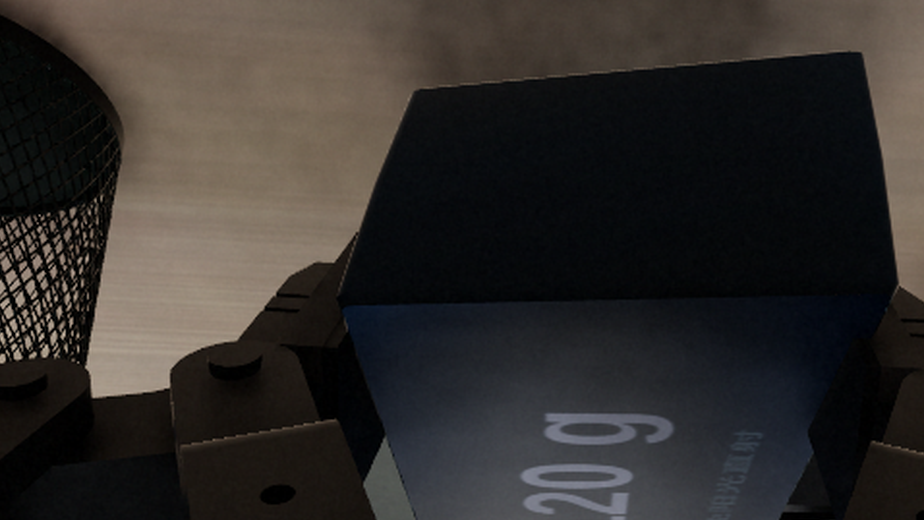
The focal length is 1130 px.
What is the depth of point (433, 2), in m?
0.188
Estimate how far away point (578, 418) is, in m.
0.139
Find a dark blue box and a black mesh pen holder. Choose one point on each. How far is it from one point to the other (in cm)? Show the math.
Dark blue box: pixel (648, 358), depth ≈ 12.5 cm
Black mesh pen holder: pixel (66, 128), depth ≈ 21.9 cm
Offset in the image plane ≈ 11.2 cm
Depth offset = 21.9 − 12.5 = 9.4 cm
Distance = √(offset in the image plane² + depth offset²) = √(11.2² + 9.4²) = 14.6 cm
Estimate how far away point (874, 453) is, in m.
0.090
